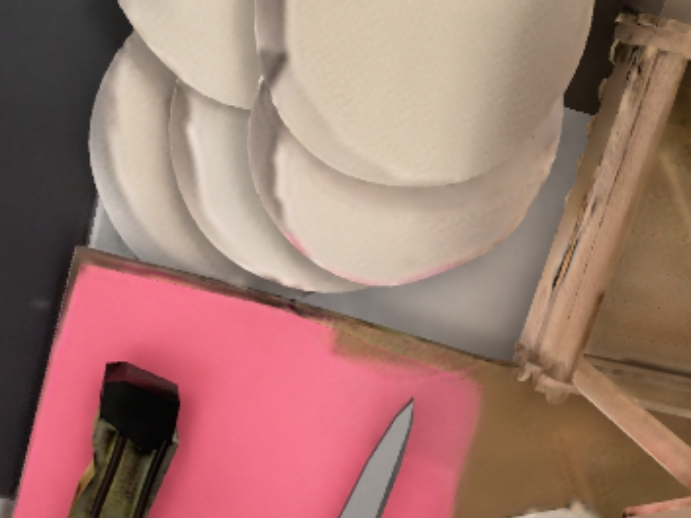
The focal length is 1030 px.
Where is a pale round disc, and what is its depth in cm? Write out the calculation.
Position in the image: (308, 202)
Edges: (252, 176), (538, 195)
Size in the image = √((538 − 252)² + (195 − 176)²) = 287 px
Real size ≈ 7.4 cm
Depth = focal length × real size / size in the image = 1030 × 7.4 / 287 = 26.6 cm
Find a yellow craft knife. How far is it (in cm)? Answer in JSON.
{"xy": [116, 509], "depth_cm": 27.0}
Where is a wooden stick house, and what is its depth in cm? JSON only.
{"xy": [680, 257], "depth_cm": 28.9}
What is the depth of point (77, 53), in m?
0.247
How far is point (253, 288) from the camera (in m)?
0.271
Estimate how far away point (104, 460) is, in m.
0.264
